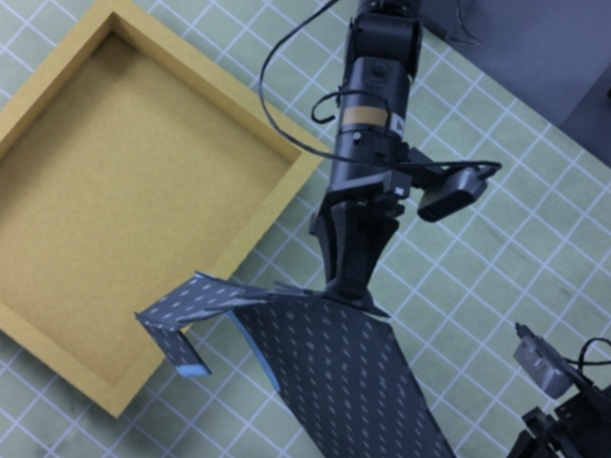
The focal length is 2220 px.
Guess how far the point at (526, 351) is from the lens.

1.97 m

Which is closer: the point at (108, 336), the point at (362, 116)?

the point at (362, 116)

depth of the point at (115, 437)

2.34 m

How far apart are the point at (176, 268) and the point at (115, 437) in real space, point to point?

0.20 m

